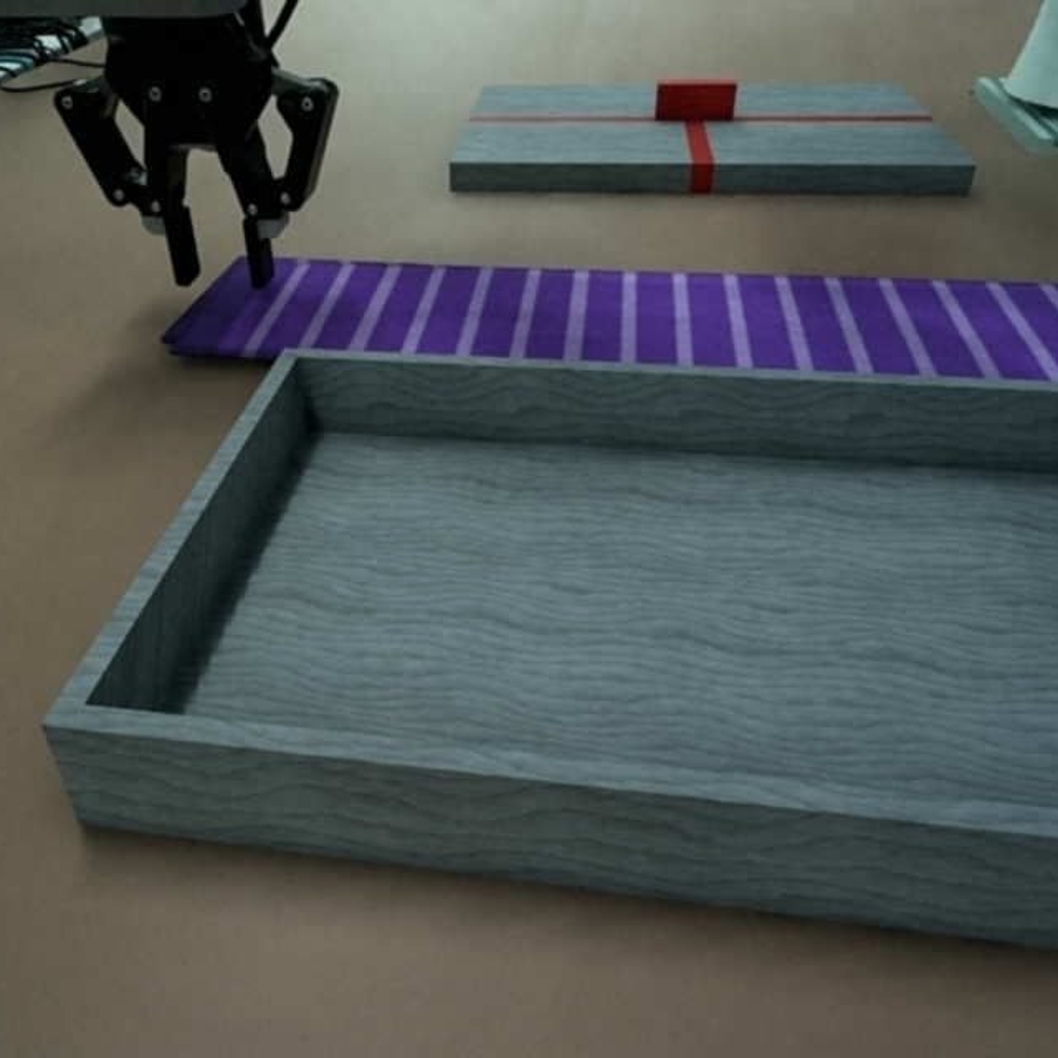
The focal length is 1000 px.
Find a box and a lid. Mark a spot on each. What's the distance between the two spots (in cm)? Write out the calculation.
Box: pixel (848, 640), depth ≈ 31.3 cm
Lid: pixel (587, 146), depth ≈ 70.3 cm
Gap in the image plane ≈ 30.4 cm
Depth gap = 70.3 - 31.3 = 39.0 cm
Distance = √(gap in the image plane² + depth gap²) = √(30.4² + 39.0²) = 49.4 cm
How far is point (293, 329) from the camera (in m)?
0.502
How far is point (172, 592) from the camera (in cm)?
30.4
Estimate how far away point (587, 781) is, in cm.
22.8
